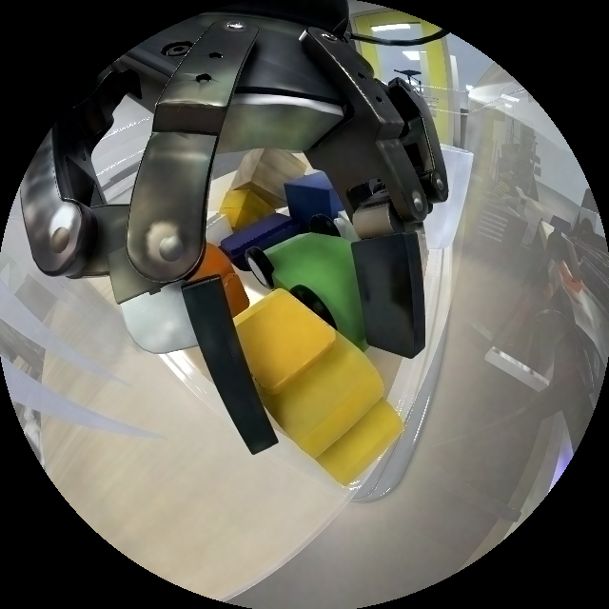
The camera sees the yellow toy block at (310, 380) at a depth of 5.7 centimetres.
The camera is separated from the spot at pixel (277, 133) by 4.3 centimetres.
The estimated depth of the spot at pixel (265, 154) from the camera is 15.3 centimetres.
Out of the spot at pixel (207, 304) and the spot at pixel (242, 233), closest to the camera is the spot at pixel (207, 304).
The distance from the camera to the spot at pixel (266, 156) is 15.4 centimetres.
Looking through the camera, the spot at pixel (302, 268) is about 11.2 centimetres away.
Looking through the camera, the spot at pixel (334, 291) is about 9.7 centimetres away.
